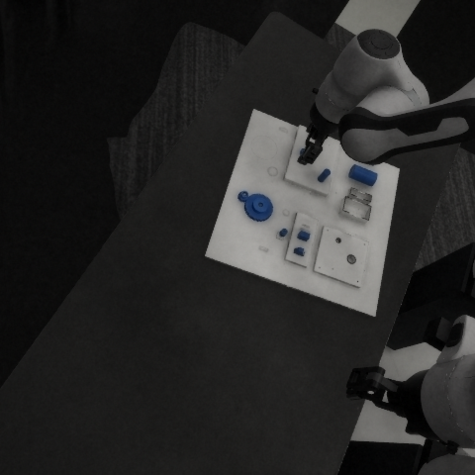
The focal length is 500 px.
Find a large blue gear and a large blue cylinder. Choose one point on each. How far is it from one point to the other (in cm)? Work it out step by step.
Large blue gear: at (257, 214), depth ≈ 105.4 cm
Large blue cylinder: at (356, 172), depth ≈ 113.9 cm
Offset in the image plane ≈ 24.7 cm
Depth offset = 113.9 - 105.4 = 8.5 cm
Straight-line distance = √(offset in the image plane² + depth offset²) = √(24.7² + 8.5²) = 26.1 cm
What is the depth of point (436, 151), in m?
1.279
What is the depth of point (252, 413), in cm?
92.6
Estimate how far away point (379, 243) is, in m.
1.125
